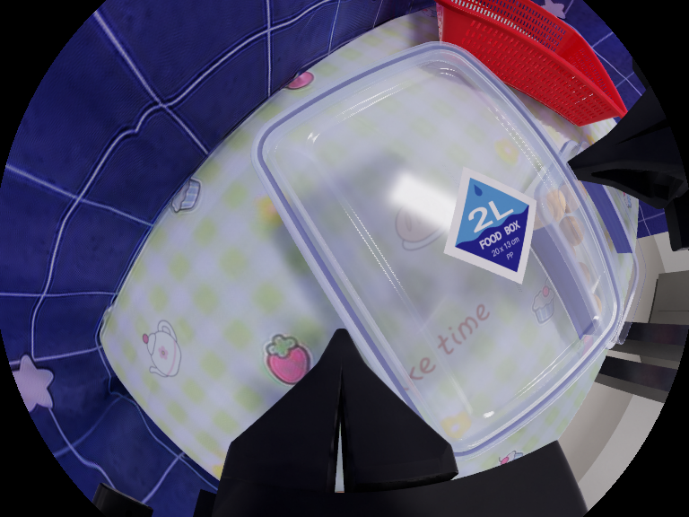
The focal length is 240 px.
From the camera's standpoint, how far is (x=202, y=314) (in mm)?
204

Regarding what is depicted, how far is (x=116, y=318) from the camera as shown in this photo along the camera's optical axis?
0.201 meters

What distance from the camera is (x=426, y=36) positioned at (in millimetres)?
249

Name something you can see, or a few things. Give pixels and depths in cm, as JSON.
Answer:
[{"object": "red plastic basket", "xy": [509, 47], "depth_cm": 16.2}, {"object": "clear lid", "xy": [474, 211], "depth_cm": 8.7}]

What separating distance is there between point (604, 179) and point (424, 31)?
364 mm

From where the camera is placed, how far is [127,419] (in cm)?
17.4

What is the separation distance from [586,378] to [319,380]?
40.3 cm

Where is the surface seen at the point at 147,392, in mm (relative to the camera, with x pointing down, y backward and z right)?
(162, -192, -238)

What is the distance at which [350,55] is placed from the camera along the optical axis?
240 millimetres

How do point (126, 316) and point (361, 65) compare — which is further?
point (361, 65)

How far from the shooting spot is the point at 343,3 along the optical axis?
161 mm

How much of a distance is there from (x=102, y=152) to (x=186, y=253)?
0.435 ft

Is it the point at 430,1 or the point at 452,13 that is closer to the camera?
the point at 452,13

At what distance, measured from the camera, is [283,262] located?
0.210m

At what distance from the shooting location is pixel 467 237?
0.287ft

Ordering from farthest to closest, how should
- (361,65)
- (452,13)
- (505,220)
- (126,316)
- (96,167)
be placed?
(361,65) > (126,316) > (452,13) > (96,167) > (505,220)

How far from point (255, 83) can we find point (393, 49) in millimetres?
201

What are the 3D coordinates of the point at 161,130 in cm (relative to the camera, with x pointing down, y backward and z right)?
(-10.0, -13.3, -14.4)
